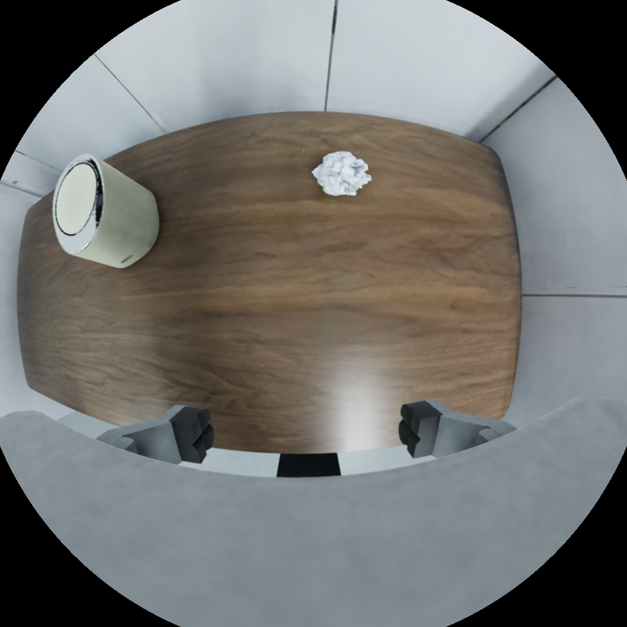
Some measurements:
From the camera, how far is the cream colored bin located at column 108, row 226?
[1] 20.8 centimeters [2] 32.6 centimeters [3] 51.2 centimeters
[1] 20.8 centimeters
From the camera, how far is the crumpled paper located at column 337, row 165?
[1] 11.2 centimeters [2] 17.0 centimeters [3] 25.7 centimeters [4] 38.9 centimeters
[3] 25.7 centimeters
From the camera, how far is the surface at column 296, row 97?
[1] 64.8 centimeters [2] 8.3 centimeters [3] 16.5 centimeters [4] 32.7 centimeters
[4] 32.7 centimeters
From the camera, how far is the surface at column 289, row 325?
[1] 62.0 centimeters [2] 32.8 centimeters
[2] 32.8 centimeters
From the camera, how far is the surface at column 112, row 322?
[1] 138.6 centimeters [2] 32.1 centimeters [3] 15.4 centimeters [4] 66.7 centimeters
[2] 32.1 centimeters
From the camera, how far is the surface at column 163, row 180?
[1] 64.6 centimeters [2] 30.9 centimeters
[2] 30.9 centimeters
